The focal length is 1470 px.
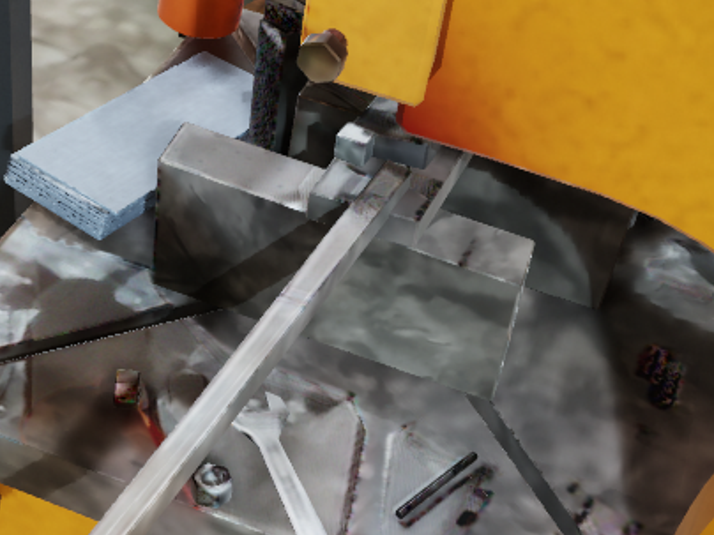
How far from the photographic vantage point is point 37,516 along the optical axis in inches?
38.01

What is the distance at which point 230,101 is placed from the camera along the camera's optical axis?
1.109 metres

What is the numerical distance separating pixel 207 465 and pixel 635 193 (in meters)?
0.316

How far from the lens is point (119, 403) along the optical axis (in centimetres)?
88.4

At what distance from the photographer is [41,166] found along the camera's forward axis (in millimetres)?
1018

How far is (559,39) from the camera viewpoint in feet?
2.075

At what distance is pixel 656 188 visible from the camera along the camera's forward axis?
2.165ft

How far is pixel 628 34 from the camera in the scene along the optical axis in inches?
24.43

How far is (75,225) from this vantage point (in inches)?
40.20

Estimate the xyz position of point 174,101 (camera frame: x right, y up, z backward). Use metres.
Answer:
(-0.137, 0.124, -1.099)

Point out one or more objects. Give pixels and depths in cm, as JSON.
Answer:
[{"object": "dark metal pin", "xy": [402, 512], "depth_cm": 85.3}, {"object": "orange oil can", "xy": [211, 2], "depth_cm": 116.6}, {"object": "open-end wrench", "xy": [265, 437], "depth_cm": 88.9}]

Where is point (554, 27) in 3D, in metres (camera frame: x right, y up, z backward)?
(0.084, 0.103, -0.630)
